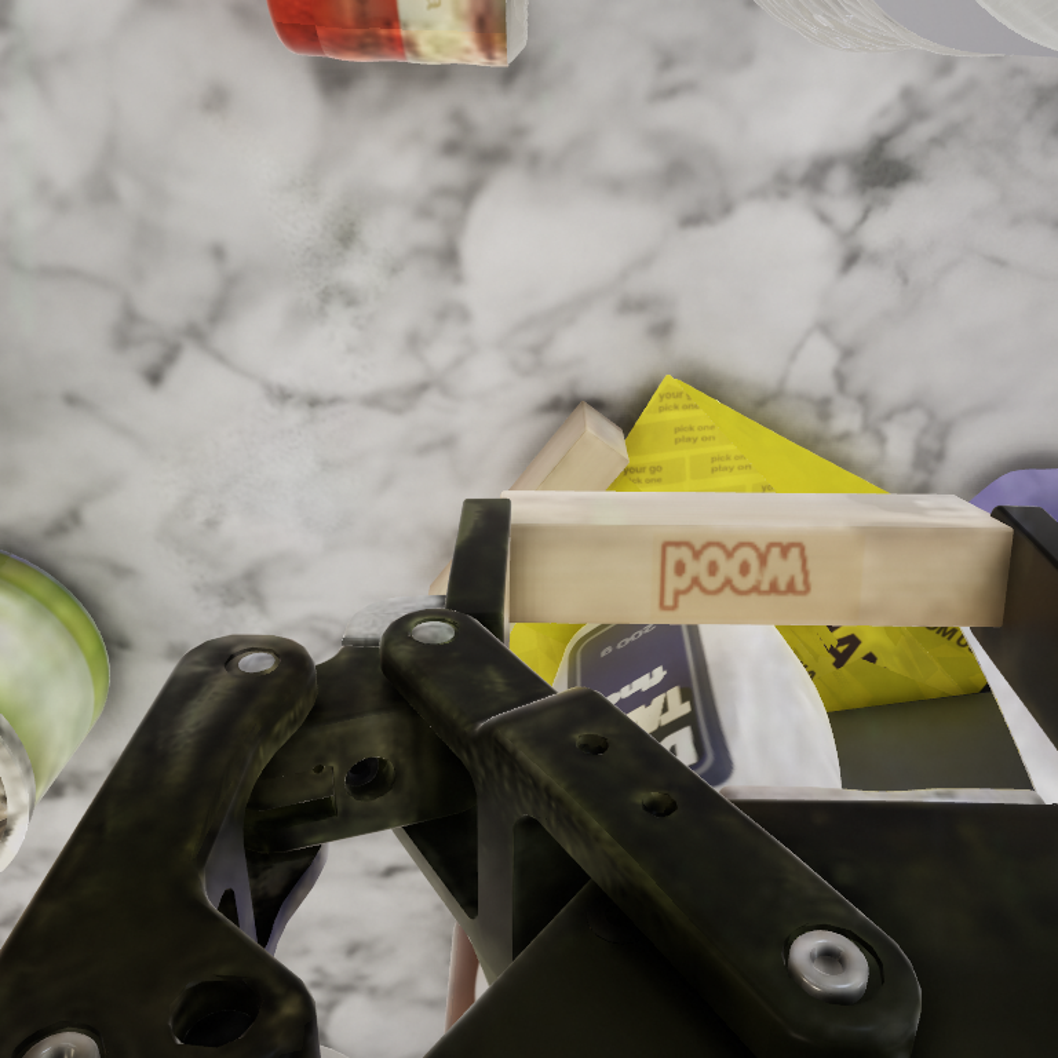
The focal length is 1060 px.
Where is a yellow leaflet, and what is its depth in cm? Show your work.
Pixel: (785, 469)
Opposite edges: (761, 476), (783, 436)
Size in the image = sqrt((783 - 761)^2 + (476 - 436)^2) = 46 px
True size: about 1.3 cm
Distance from the camera = focal length * true size / size in the image = 1060 * 1.3 / 46 = 30.0 cm
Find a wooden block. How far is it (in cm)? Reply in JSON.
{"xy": [626, 561], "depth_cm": 15.1}
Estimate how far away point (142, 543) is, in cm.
31.7
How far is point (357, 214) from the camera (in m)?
0.276
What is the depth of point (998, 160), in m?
0.270
